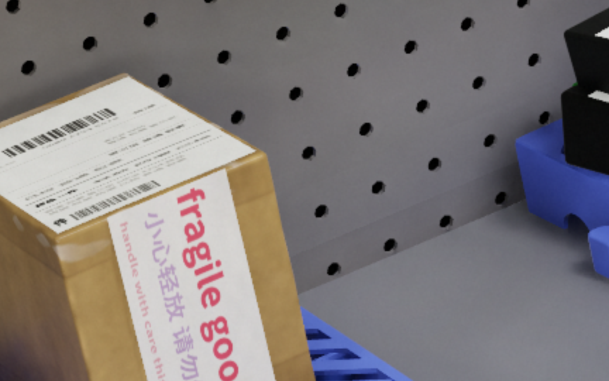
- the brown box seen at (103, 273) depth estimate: 1.40m.
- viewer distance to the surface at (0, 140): 1.47m.
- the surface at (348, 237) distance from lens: 1.61m.
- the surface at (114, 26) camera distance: 1.53m.
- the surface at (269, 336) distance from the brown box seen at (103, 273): 0.07m.
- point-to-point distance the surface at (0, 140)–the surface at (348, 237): 0.19m.
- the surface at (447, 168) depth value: 1.62m.
